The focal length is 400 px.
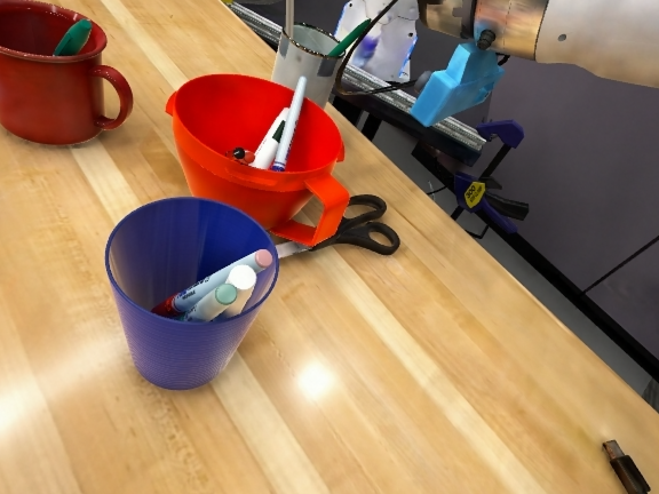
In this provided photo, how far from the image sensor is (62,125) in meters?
0.327

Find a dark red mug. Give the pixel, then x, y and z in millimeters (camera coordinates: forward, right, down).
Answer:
(71, 89), at (312, -200, -122)

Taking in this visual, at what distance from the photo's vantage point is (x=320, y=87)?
44.6 cm

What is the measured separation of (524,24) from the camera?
0.271 meters

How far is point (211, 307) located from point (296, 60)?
0.347m

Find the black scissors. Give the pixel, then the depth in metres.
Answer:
[360, 234], 0.381 metres

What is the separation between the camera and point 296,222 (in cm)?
36.7

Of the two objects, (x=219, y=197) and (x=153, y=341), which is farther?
(x=219, y=197)

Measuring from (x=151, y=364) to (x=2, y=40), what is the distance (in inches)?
11.88

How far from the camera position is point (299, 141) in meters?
0.394

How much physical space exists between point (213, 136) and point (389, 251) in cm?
19.9

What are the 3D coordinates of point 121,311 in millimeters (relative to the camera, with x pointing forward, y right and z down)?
(188, -97, 30)

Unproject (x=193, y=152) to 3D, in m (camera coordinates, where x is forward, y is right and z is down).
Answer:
(0.286, -0.096, -0.068)

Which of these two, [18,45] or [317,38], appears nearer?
[18,45]

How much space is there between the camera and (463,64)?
309mm

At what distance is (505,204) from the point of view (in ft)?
2.514

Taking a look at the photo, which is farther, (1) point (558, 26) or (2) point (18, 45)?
(2) point (18, 45)

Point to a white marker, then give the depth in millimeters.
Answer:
(294, 116), 360 millimeters

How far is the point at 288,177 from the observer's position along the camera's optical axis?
0.954 feet

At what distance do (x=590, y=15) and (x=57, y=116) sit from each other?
0.388 m
